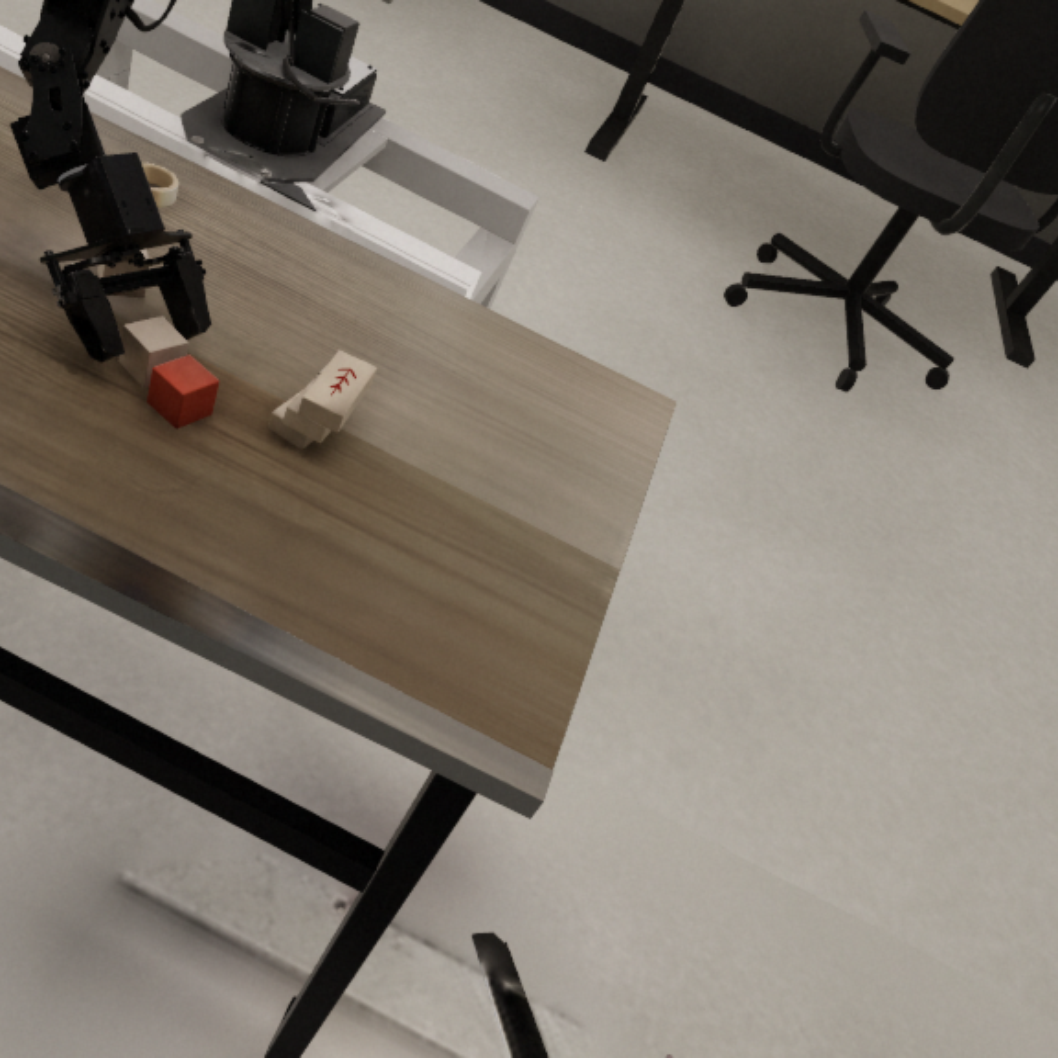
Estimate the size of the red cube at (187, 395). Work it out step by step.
Real span ~ 4.4 cm
Endpoints: (156, 367), (209, 415)
Apparent span = sqrt((209 - 156)**2 + (415 - 367)**2) = 72 px
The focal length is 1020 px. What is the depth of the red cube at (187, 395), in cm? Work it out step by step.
Depth = focal length * real span / apparent span = 1020 * 4.4 / 72 = 62.3 cm
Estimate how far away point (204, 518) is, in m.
0.58
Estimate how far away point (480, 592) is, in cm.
60.7
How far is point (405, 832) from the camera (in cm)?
72.1
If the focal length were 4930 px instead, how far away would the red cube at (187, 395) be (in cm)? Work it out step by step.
Depth = focal length * real span / apparent span = 4930 * 4.4 / 72 = 301.3 cm
